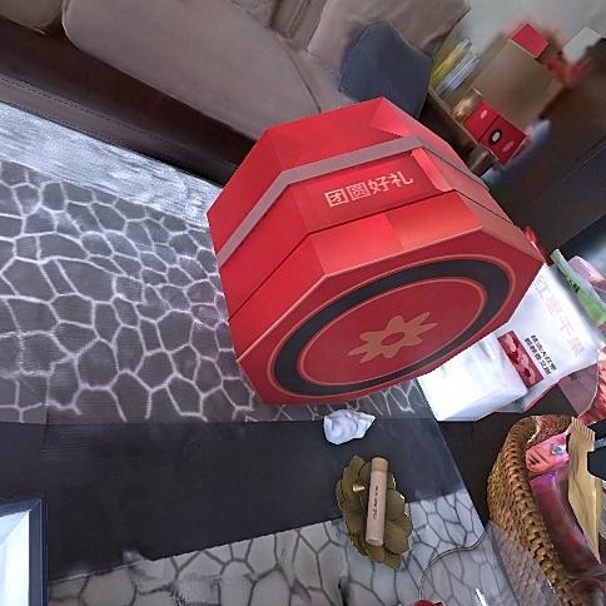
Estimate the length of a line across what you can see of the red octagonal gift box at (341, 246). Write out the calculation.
Physical size: about 23.6 cm
Edge pixels: (222, 285), (492, 197)
Size in the image = sqrt((492 - 222)^2 + (285 - 197)^2) = 284 px
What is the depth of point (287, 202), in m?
0.310
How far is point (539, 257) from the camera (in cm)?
33.1
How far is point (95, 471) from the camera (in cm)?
27.7
